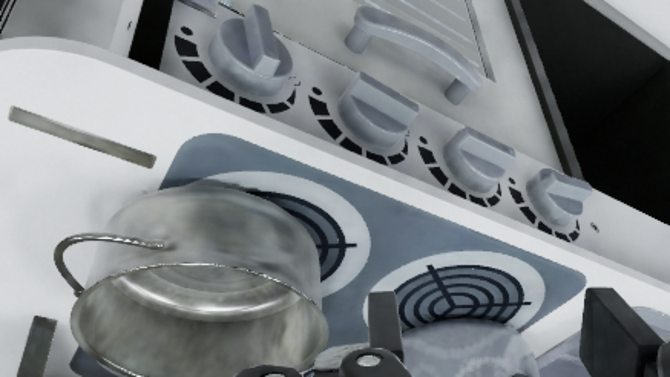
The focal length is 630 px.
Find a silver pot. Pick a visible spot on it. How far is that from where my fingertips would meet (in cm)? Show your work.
Where the fingertips would meet: at (486, 318), depth ≈ 17.3 cm
Silver pot: at (180, 305), depth ≈ 37.3 cm
Ahead = object depth - fingertip depth = 37.3 - 17.3 = 20.0 cm
Right of the fingertips ≈ -15.1 cm
Down from the fingertips ≈ 0.6 cm
Distance = √(ahead² + right² + down²) = √(20.0² + (-15.1)² + 0.6²) = 25.1 cm
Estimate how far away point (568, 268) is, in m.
0.386
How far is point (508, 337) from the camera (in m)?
0.414
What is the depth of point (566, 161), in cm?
47.4
